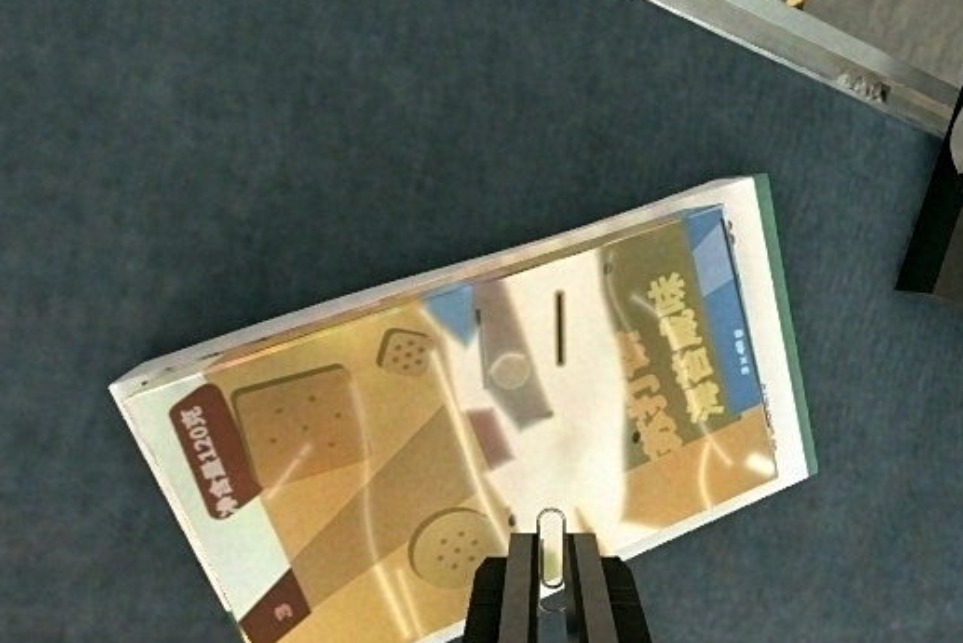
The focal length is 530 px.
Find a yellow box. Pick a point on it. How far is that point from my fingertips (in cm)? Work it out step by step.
Where the fingertips would meet: at (553, 587), depth ≈ 12.0 cm
Yellow box: at (343, 457), depth ≈ 13.3 cm
Ahead = object depth - fingertip depth = 13.3 - 12.0 = 1.3 cm
Right of the fingertips ≈ -5.2 cm
Down from the fingertips ≈ -2.6 cm
Total distance = √(ahead² + right² + down²) = √(1.3² + (-5.2)² + (-2.6)²) = 6.0 cm
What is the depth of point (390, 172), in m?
0.164
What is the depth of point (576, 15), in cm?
17.0
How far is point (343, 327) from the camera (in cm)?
12.8
